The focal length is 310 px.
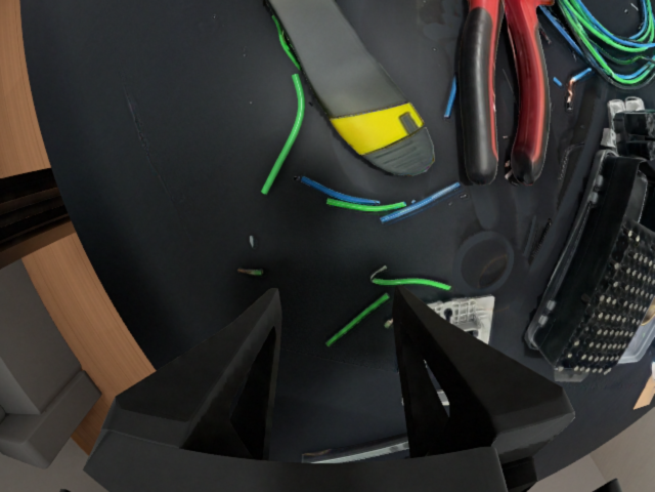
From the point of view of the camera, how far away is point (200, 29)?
147mm

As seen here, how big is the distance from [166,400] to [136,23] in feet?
0.723

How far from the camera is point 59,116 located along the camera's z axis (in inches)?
6.35

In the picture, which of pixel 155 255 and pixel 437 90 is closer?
pixel 437 90

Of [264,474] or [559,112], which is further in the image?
[559,112]

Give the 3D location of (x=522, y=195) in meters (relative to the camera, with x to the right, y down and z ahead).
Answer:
(0.125, -0.033, 0.174)

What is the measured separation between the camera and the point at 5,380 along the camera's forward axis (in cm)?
84.4

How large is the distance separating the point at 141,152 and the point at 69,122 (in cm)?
7.7

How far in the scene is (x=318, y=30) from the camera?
13.4cm

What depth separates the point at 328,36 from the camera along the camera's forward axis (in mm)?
135

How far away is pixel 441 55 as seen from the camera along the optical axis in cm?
15.0

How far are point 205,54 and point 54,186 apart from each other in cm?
42.1

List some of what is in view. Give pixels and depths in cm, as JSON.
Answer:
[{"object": "combination pliers", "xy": [481, 97], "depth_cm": 13.7}, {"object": "green wire offcut", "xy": [386, 296], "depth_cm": 19.3}, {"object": "black bit holder", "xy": [601, 294], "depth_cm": 14.3}, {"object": "screwdriver bit case", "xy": [594, 177], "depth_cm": 15.9}]

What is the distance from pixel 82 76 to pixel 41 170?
12.35 inches

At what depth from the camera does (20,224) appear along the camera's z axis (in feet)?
0.898

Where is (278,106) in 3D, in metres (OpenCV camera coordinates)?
(-0.027, -0.078, 0.163)

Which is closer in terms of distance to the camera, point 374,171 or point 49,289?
point 374,171

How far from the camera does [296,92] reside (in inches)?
6.31
